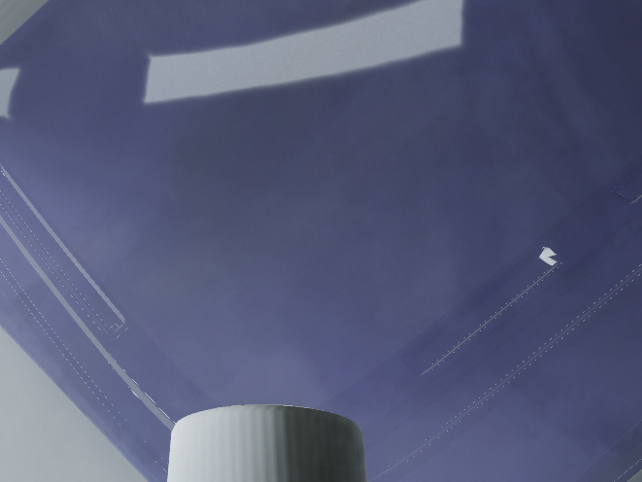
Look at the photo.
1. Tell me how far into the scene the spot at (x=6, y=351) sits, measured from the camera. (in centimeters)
Looks like 18.4 centimeters.
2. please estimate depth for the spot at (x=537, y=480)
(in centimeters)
Roughly 18.2 centimeters from the viewpoint.
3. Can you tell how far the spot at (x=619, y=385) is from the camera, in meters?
It's roughly 0.188 meters from the lens.
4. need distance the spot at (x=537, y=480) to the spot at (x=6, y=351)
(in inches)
The distance is about 4.7 inches.
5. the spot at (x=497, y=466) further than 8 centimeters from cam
yes
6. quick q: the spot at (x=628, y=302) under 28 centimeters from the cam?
yes
